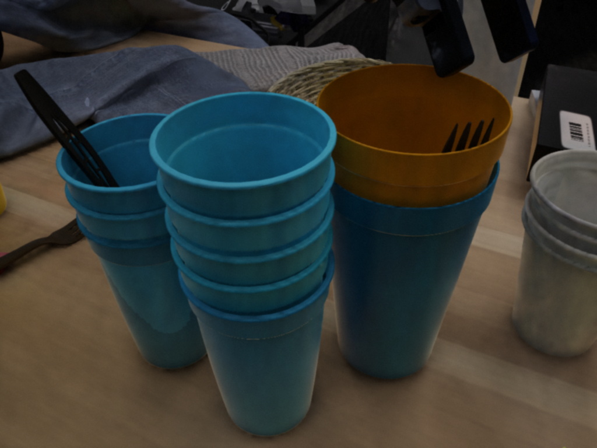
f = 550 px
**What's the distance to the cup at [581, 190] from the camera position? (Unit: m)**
0.352 m.

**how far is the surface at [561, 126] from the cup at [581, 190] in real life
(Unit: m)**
0.154 m.

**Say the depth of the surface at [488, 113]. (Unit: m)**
0.278 m.

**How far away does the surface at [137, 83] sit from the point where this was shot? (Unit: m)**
0.629 m.

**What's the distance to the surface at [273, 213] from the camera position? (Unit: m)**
0.212 m.

